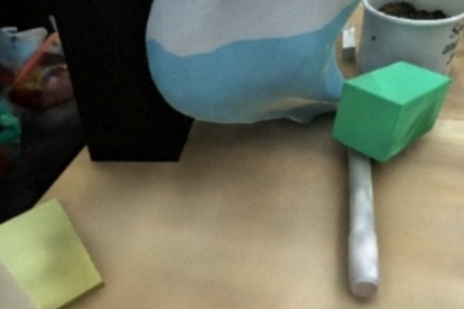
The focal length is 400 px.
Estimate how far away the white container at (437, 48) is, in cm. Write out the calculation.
Physical size ≈ 7.1 cm
Opposite edges: (362, 25), (463, 27)
Size in pixels = √((463 - 362)² + (27 - 25)²) = 101 px
Depth = focal length × physical size / size in pixels = 400 × 7.1 / 101 = 28.1 cm
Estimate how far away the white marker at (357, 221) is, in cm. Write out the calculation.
Physical size ≈ 1.2 cm
Opposite edges: (349, 222), (374, 221)
Size in pixels = √((374 - 349)² + (222 - 221)²) = 25 px
Depth = focal length × physical size / size in pixels = 400 × 1.2 / 25 = 19.2 cm
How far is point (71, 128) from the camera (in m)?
0.727
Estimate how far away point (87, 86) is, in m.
0.230
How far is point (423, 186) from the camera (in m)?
0.241
